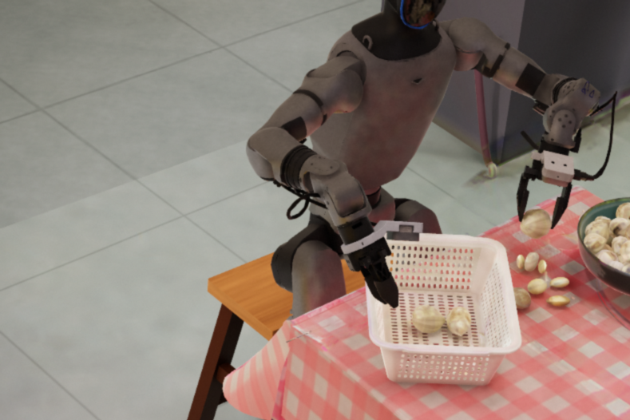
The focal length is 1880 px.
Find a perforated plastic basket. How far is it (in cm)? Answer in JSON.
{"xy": [393, 360], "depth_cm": 284.8}
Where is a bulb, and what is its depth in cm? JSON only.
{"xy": [529, 224], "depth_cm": 301.4}
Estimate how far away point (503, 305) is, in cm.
294.9
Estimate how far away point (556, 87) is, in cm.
308.8
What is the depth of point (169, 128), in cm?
483.6
